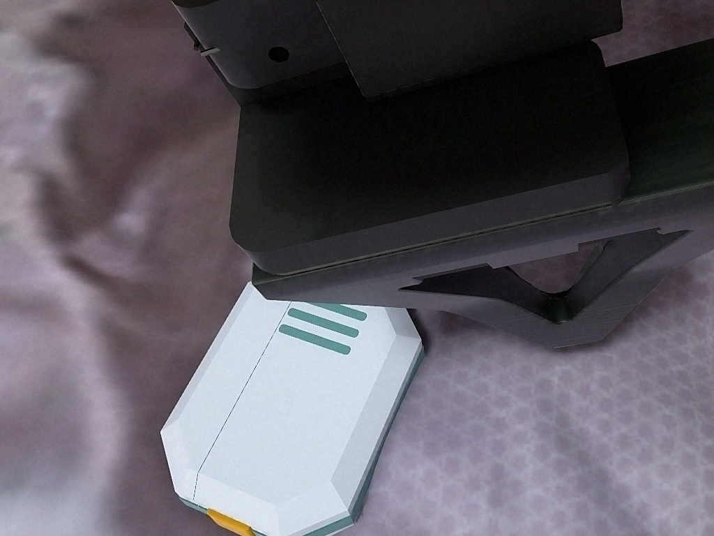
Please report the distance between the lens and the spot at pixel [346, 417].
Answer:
About 155 mm.
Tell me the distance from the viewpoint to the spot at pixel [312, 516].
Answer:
It's roughly 148 mm from the lens.
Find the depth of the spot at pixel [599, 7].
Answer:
Approximately 82 mm.
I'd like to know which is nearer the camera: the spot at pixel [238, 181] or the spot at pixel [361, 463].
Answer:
The spot at pixel [238, 181] is nearer.
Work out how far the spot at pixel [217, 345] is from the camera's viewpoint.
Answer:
Depth: 170 mm.
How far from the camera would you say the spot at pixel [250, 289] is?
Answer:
177 mm, roughly.
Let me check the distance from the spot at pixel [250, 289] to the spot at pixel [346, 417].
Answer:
It's about 41 mm.
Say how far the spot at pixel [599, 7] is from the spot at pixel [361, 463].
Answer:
About 102 mm, straight-line.
